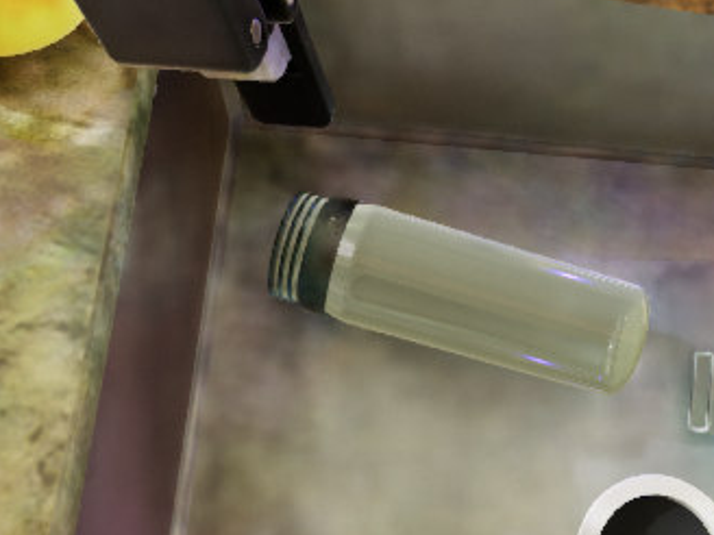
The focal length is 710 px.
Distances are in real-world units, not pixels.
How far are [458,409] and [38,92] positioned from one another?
25.2 cm

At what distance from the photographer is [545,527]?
386 millimetres

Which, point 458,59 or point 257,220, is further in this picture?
point 257,220

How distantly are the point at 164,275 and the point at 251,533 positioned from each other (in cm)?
14.2

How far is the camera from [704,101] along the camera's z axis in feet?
1.409

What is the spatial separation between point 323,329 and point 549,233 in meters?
0.160

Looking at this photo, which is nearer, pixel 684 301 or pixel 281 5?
pixel 281 5

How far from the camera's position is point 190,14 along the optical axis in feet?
0.449

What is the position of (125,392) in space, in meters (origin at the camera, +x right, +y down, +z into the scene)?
(-0.086, 0.050, 0.307)

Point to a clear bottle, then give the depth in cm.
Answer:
[499, 292], 37.4 cm

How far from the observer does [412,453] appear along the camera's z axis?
404mm

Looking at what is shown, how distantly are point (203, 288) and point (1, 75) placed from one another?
6.11 inches

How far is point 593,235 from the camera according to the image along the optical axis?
0.463m

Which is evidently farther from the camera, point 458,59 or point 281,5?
point 458,59

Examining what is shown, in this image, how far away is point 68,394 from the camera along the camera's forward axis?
0.258 metres

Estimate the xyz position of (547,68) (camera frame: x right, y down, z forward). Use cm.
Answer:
(11.5, -12.0, 42.0)

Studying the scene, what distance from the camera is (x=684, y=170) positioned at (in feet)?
1.594

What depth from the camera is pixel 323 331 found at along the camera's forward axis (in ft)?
1.428
